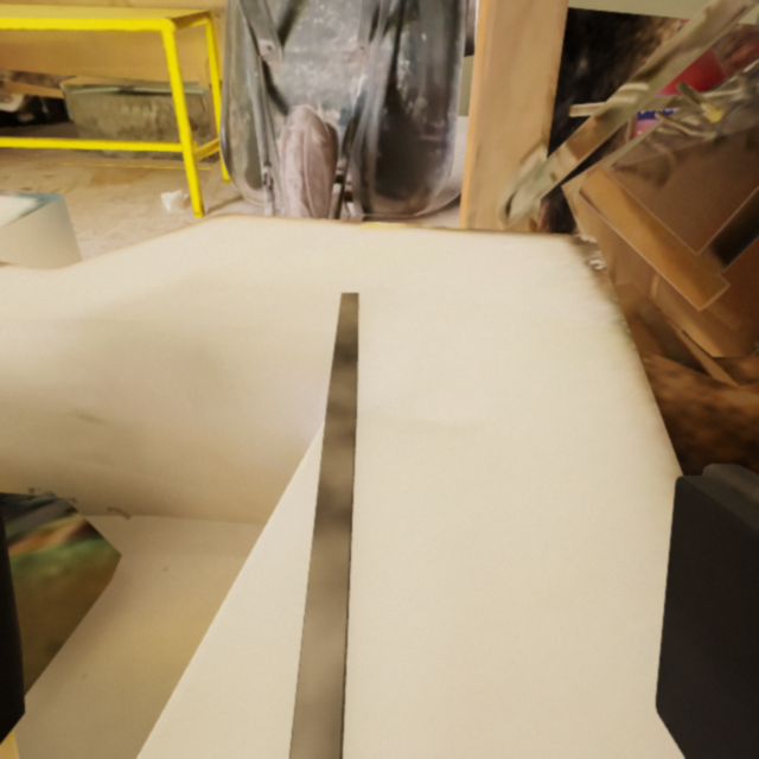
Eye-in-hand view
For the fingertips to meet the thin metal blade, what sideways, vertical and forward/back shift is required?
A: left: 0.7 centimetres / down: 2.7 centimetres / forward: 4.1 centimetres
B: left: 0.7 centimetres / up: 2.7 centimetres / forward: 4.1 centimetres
A

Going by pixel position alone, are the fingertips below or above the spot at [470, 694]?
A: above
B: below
A

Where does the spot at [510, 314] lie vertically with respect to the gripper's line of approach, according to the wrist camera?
up: 1.8 centimetres

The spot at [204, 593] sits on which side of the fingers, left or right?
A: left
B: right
A

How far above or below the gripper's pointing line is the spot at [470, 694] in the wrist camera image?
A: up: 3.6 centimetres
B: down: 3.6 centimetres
B

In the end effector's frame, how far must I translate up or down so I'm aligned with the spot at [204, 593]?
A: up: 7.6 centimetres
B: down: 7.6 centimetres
B

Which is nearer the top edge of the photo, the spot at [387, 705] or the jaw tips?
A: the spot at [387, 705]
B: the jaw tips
B

